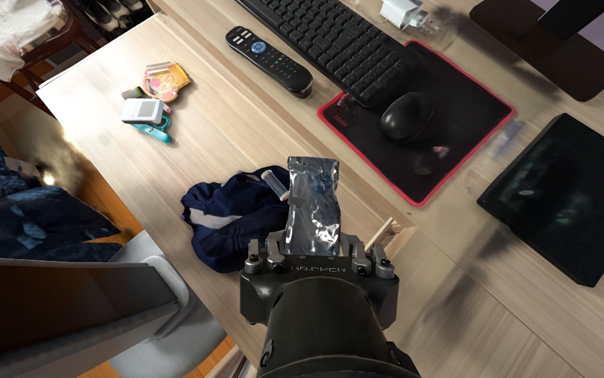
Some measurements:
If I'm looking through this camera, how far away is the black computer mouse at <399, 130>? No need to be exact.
~11 inches
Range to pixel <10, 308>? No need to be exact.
~11 inches
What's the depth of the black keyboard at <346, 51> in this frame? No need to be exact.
~13 inches
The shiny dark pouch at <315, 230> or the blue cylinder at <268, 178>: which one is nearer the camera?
The shiny dark pouch
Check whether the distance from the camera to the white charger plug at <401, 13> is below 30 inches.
Yes
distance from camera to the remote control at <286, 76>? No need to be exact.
~12 inches
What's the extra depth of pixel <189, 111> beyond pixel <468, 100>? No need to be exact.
~4 inches
